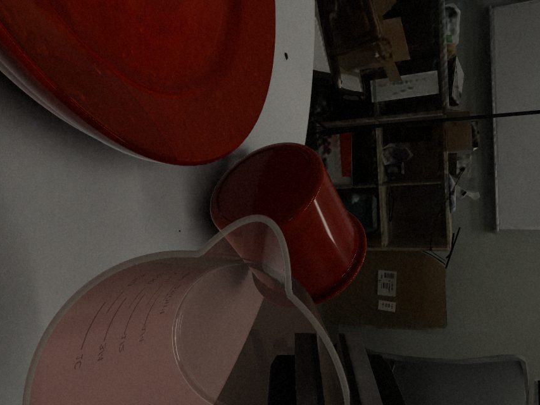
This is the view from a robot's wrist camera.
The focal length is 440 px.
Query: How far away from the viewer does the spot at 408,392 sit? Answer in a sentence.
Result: The distance from the camera to the spot at 408,392 is 72.6 inches.
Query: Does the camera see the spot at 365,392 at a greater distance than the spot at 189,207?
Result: no
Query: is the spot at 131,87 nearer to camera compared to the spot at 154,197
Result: yes
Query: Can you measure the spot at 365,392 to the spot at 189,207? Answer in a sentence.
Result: Going straight from the spot at 365,392 to the spot at 189,207 covers 7.6 inches.
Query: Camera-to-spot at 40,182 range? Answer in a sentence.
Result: By my estimate, the spot at 40,182 is 7.1 inches from the camera.
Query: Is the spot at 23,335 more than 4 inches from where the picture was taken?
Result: yes
